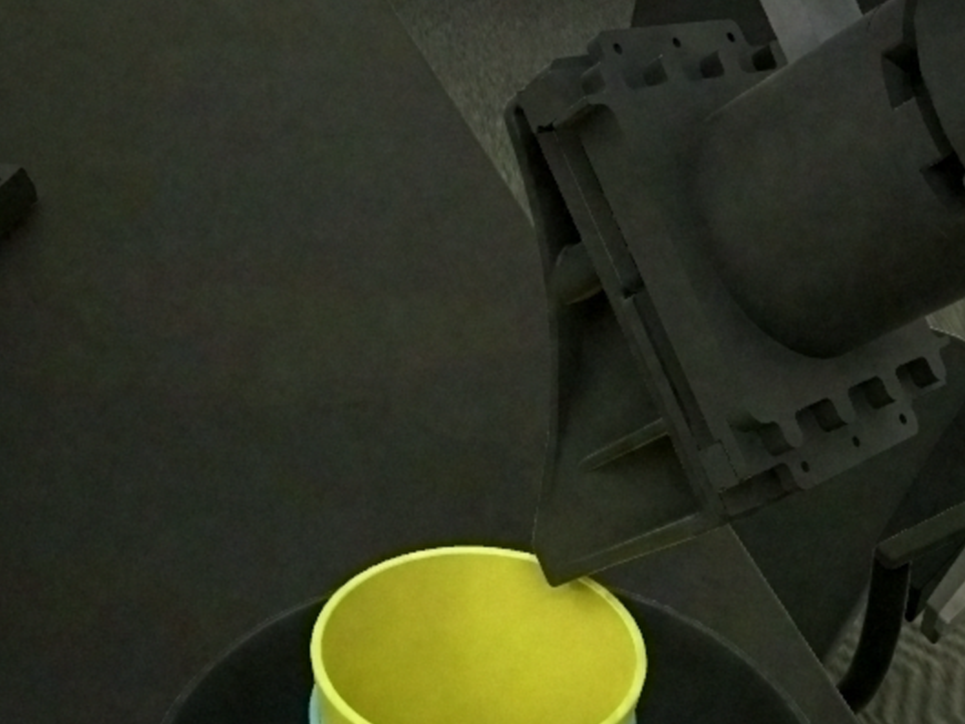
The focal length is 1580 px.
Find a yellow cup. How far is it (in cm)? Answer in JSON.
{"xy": [506, 695], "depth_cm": 41.9}
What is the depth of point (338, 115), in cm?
91.7
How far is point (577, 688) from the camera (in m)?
0.405
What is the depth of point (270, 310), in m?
0.716
